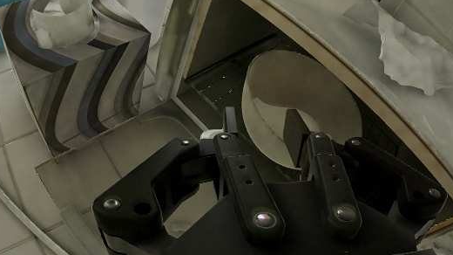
Q1. distance left right from fingers to the tissue at pixel column 48, row 29?
A1. For the tissue at pixel column 48, row 29: 151 mm left.

Q2. sideways + vertical offset from gripper axis to the point at column 315, row 120
A2. About 80 mm right and 46 mm down.

Q3. how far ahead of the gripper tips is the tissue at pixel column 48, row 29 along its axis
A3. 10 mm ahead.

Q4. How far ahead of the fingertips, along the gripper's axis, is the point at column 315, row 120?
A4. 96 mm in the pointing direction.

Q5. tool tip to the point at column 251, row 41, distance please
A5. About 207 mm from the point at column 251, row 41.

Q6. vertical offset, wrist-cam image, gripper line to the tissue at pixel column 48, row 29
A6. Target offset 63 mm up.

